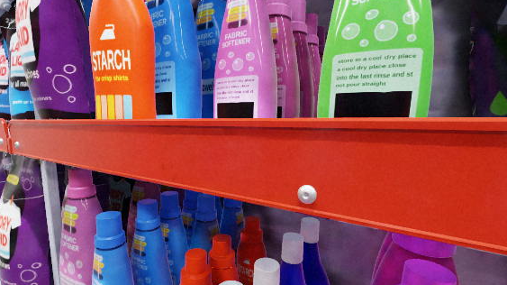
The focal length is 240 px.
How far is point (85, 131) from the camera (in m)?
0.24
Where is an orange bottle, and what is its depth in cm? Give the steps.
Position in the image: (119, 95)
Edge pixels: (89, 28), (153, 27)
Apparent size = √((153 − 89)² + (28 − 27)²) = 64 px
True size ≈ 5.4 cm
Depth = focal length × true size ÷ apparent size = 240 × 5.4 ÷ 64 = 20.2 cm
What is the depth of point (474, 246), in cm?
9.2
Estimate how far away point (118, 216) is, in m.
0.33
